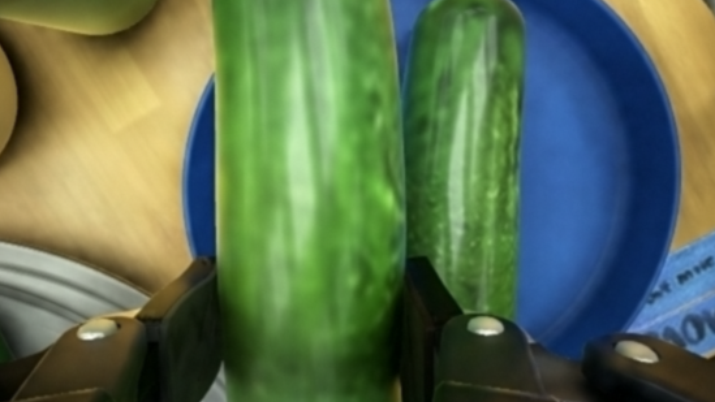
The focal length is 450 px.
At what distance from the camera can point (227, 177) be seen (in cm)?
8.4

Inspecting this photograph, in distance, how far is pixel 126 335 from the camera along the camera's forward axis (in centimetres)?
6.2

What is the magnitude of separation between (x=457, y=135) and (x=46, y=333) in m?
0.191

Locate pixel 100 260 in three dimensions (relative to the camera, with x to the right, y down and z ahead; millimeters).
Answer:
(-112, 26, 190)

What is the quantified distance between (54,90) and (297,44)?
15.4 centimetres

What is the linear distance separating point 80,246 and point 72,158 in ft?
0.126

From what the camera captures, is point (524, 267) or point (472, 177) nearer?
point (472, 177)

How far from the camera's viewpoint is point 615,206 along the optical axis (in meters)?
0.193

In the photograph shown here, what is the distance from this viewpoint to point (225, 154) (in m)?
0.084

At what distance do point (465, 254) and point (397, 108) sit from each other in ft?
0.226

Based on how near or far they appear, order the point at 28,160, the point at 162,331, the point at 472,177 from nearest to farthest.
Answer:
the point at 162,331 → the point at 472,177 → the point at 28,160

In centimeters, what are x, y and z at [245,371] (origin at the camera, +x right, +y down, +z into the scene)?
(-2.2, 3.3, 8.7)

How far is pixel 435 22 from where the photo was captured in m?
0.146

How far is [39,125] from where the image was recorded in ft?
0.589

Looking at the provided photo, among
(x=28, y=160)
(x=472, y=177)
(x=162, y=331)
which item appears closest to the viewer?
(x=162, y=331)

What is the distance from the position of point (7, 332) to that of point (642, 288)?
26.5cm

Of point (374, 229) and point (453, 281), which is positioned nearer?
point (374, 229)

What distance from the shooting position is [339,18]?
0.078 meters

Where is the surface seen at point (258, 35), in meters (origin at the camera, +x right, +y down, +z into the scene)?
(-0.018, -0.029, 0.078)

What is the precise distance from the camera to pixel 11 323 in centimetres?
18.9

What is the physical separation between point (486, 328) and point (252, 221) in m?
0.043

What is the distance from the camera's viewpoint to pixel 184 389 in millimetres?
77

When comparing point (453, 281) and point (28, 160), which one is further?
point (28, 160)
